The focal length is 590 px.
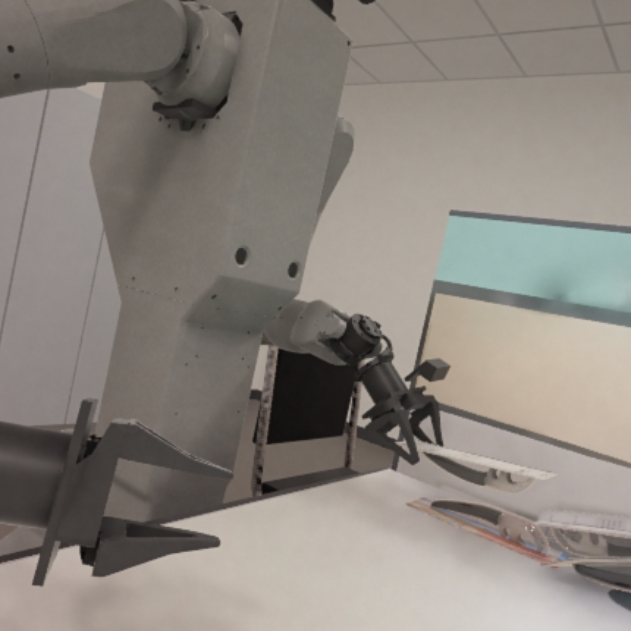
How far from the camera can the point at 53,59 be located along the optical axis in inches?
27.27

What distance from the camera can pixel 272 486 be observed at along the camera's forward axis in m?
1.592

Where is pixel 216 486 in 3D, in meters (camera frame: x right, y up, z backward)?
(-0.165, -0.285, -0.975)

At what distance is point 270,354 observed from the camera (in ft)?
5.231

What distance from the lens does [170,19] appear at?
761 mm

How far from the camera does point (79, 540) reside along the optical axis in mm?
328

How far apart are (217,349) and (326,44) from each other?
0.495m

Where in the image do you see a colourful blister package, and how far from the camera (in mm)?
(520, 534), 782 mm

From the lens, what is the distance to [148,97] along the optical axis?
0.952 metres

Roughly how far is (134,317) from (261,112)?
0.366 meters

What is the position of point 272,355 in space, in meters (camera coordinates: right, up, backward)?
(-0.117, -0.110, -1.594)

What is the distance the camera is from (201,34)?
2.657 feet

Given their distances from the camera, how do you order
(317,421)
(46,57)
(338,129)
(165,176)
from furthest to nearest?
(317,421)
(338,129)
(165,176)
(46,57)

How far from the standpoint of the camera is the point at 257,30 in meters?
0.822

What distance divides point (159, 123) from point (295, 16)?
0.266 meters

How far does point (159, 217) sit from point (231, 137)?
0.573 ft

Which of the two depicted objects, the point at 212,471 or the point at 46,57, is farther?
the point at 46,57

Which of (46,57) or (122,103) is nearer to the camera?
(46,57)
